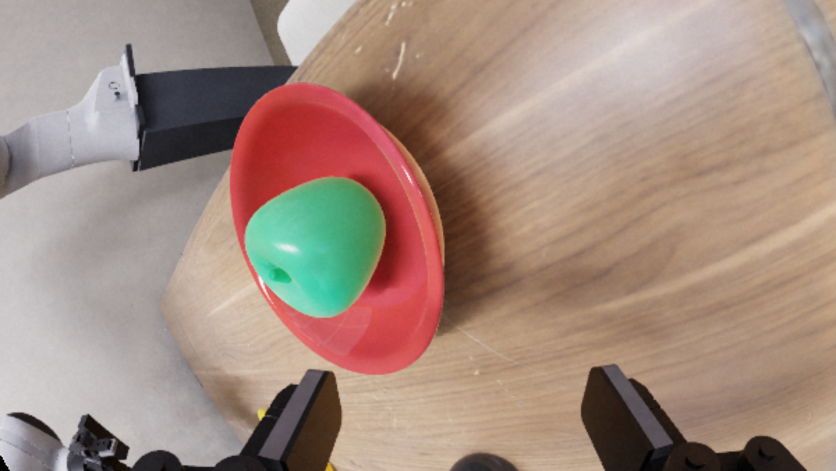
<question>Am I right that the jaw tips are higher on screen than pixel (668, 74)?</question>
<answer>No.</answer>
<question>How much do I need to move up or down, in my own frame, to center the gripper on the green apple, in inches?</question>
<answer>That's 1.2in up, gripper frame.</answer>
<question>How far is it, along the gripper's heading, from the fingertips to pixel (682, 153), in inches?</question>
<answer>Still 1.8in.</answer>
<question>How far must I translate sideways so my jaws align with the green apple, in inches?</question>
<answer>Best guess: 2.3in left.</answer>
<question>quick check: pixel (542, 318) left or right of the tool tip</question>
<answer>Looks like right.</answer>
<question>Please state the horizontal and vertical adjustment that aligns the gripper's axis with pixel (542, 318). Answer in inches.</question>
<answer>The gripper should go 1.9in right and 0.8in down.</answer>
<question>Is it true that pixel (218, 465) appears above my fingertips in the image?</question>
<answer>No.</answer>
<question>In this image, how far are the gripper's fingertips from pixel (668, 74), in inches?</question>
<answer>About 5.6in straight-line.</answer>
